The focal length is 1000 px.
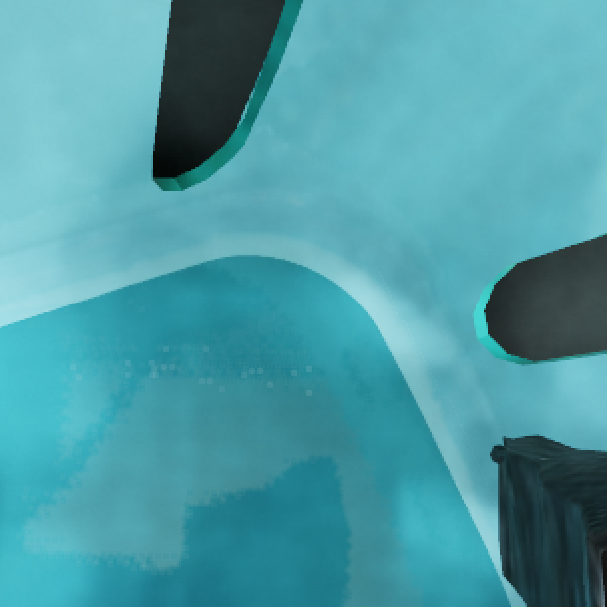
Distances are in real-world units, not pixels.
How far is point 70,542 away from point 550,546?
6.0 centimetres

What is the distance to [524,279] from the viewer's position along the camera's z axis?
0.147 meters

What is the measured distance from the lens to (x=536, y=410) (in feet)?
0.419

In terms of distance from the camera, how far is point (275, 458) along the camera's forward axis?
0.423 feet

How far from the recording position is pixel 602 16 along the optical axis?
9.2 cm

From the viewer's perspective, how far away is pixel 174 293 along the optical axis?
0.129 meters

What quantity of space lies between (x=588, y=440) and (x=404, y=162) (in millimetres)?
40

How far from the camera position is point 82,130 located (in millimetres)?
99

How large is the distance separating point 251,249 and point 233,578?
0.139ft

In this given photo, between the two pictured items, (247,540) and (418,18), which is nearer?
(418,18)

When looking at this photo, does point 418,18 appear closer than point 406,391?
Yes

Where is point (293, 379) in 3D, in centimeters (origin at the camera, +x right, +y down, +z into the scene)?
(-0.1, 1.0, 13.2)

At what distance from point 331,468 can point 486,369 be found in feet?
0.080

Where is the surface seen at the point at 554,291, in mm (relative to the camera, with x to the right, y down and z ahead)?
(37, -2, 148)

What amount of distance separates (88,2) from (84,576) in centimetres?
7.1

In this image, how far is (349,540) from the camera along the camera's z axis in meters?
0.130

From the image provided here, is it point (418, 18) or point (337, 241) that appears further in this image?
point (337, 241)

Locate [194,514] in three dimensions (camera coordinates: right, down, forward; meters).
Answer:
(-0.014, 0.027, 0.125)

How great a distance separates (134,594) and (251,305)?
3.9 centimetres

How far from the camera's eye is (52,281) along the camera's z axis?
124 mm

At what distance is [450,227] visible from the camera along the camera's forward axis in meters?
0.126
